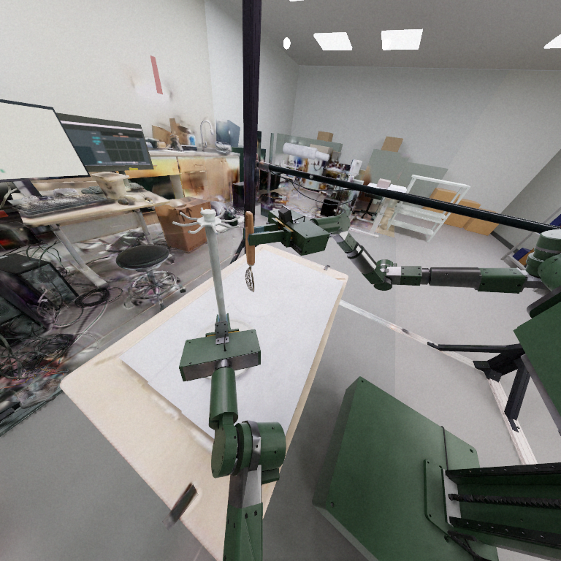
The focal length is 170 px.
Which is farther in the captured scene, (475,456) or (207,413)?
(475,456)

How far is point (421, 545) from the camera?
1.779 ft

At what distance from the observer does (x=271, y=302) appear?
737 millimetres

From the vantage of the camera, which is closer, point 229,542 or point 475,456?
point 229,542

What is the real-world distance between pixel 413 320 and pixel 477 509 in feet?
4.350

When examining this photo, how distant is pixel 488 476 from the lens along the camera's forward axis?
52.2cm

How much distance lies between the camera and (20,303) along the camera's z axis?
1.088m

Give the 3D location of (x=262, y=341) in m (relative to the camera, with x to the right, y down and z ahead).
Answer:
(-0.062, 0.212, 0.596)

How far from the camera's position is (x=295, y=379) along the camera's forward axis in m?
0.515

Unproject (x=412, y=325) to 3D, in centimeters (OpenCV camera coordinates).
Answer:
(121.7, 41.5, 158.5)

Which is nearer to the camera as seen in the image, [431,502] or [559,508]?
[559,508]

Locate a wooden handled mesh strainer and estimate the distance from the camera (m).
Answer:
(247, 226), 0.339 m

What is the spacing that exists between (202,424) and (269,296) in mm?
463

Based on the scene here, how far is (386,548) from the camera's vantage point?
1.738 feet

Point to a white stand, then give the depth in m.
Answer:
[212, 232], 0.309 m

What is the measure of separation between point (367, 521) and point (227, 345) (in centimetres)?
78.8

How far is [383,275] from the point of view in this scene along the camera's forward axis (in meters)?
0.632

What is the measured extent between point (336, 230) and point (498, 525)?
0.878m

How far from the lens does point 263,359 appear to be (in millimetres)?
550
